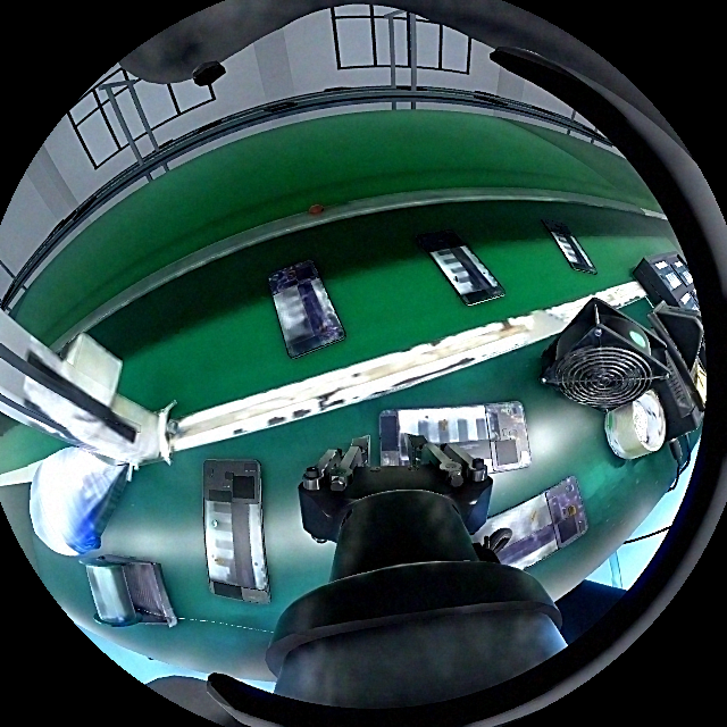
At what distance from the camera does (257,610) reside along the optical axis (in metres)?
0.179

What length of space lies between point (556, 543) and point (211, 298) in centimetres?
57.4

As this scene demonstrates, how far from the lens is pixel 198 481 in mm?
247

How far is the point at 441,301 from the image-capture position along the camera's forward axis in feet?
1.124

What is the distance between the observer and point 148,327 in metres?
0.366

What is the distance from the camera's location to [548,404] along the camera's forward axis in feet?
0.860

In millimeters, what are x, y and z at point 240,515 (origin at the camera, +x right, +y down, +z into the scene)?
(-128, 157, 227)

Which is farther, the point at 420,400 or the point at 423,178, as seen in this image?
the point at 423,178

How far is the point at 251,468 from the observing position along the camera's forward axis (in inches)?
9.75

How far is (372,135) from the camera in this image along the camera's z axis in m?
0.710

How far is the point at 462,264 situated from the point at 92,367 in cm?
49.5

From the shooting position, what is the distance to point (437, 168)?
54.2 centimetres

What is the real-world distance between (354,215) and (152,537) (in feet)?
1.967

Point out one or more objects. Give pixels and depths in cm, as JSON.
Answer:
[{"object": "round container", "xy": [641, 424], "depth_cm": 19.3}, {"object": "black fan", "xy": [594, 370], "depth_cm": 20.1}, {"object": "spool holder", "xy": [148, 576], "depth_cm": 18.0}, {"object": "green conveyor belt", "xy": [377, 274], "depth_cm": 37.1}, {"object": "dark grey tray", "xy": [646, 270], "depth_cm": 31.2}, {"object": "plastic bag", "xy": [89, 491], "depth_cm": 19.7}]

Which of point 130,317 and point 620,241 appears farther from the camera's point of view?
point 620,241

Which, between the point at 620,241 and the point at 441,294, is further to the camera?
the point at 620,241

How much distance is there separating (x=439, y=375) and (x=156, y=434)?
1.147ft

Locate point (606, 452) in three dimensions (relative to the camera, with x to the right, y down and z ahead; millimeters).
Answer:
(304, 112, 224)
